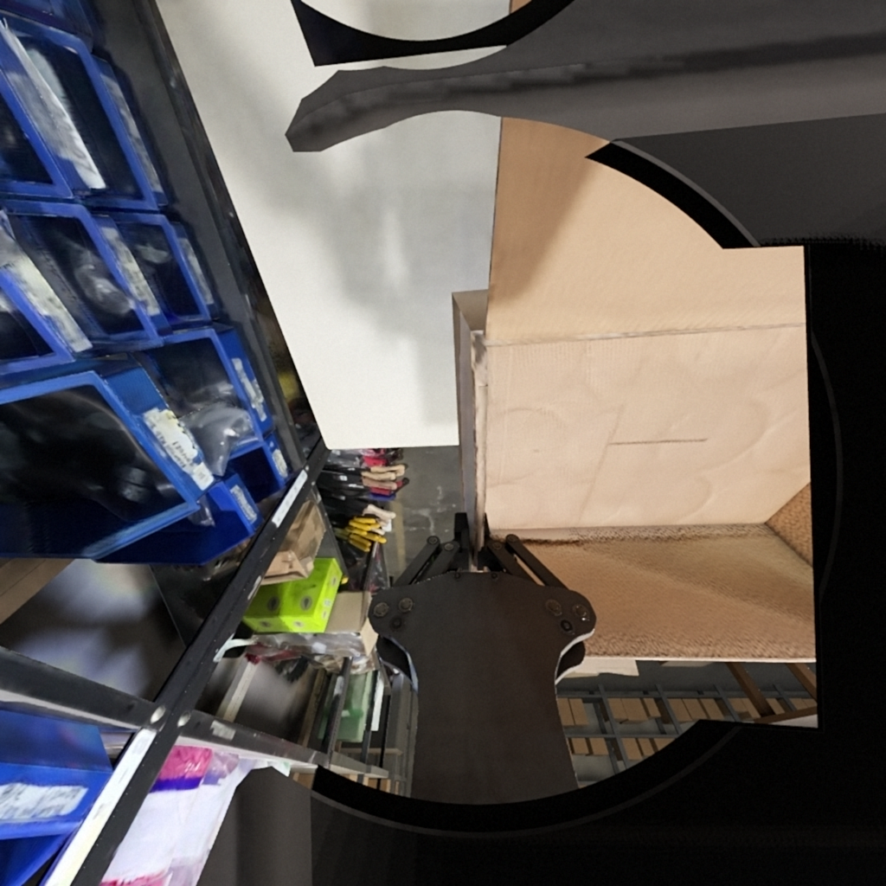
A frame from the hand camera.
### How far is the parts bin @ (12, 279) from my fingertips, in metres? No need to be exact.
0.44 metres

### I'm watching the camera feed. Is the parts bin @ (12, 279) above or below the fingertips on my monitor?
above

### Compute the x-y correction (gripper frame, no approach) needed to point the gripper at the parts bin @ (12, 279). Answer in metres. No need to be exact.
left: 0.40 metres / up: 0.15 metres

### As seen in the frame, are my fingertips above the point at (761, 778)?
yes

